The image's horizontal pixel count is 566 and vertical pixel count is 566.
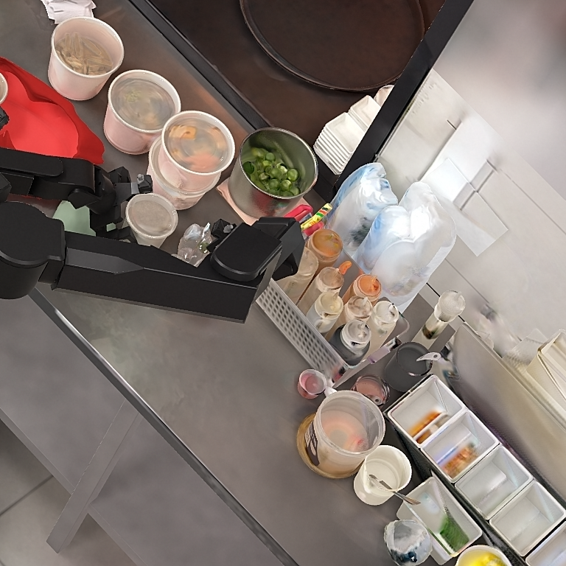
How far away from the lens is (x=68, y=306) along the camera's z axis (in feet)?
13.47

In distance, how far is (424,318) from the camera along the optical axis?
14.241 feet

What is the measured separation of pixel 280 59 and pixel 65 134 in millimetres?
484

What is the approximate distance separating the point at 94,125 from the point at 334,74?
51.1cm

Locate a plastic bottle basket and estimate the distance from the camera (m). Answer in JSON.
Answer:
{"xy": [276, 313], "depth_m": 4.193}

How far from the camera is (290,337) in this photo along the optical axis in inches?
165.52

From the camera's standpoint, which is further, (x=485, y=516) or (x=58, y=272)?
(x=485, y=516)

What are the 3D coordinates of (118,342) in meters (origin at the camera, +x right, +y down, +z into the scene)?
(-0.300, 0.108, 4.102)

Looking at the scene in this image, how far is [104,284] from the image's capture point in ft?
11.77

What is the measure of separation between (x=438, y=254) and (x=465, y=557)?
54.7cm

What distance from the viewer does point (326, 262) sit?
4.15m

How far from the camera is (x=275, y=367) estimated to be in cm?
418.0

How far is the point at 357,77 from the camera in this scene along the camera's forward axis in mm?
4520

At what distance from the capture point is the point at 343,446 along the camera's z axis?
13.443 feet

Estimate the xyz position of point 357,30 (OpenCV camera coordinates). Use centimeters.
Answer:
(15.0, -51.3, 458.1)

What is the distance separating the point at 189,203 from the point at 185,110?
9.21 inches
